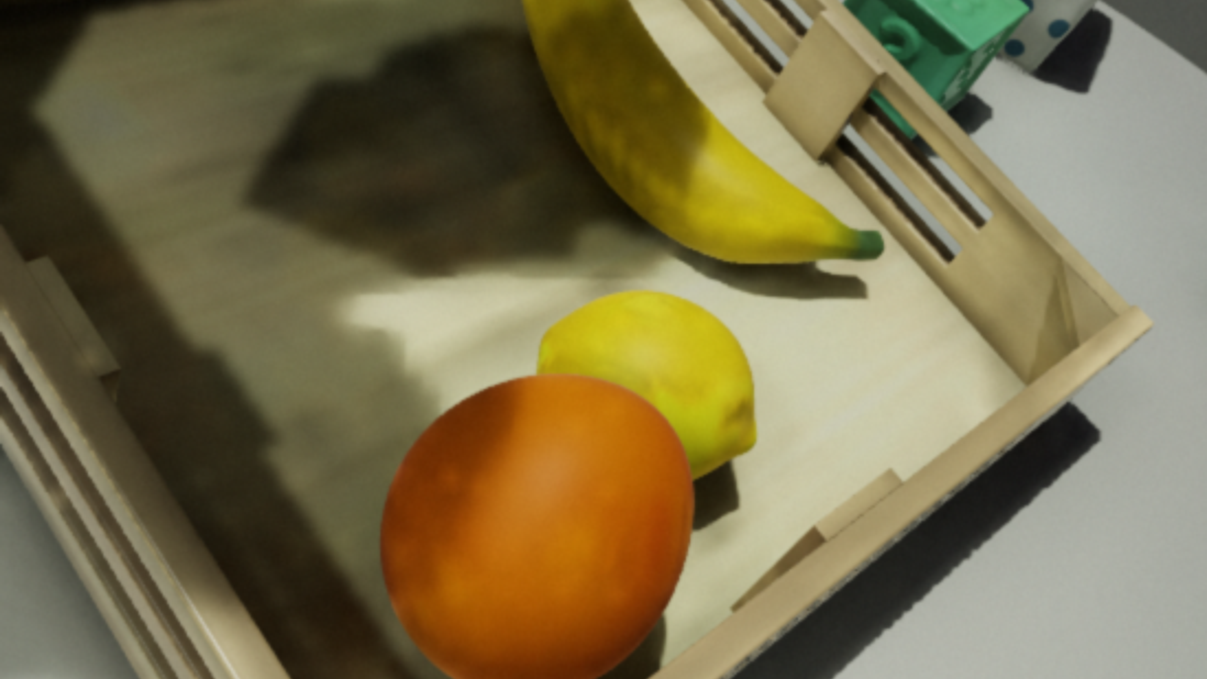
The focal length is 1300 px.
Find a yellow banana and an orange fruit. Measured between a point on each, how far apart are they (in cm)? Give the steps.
Yellow banana: at (731, 203), depth ≈ 41.1 cm
Orange fruit: at (590, 493), depth ≈ 27.4 cm
Difference across the image ≈ 6.7 cm
Depth difference = 41.1 − 27.4 = 13.7 cm
Straight-line distance = √(difference across the image² + depth difference²) = √(6.7² + 13.7²) = 15.3 cm
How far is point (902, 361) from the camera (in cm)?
43.8
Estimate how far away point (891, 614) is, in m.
0.38
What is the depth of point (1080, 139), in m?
0.59
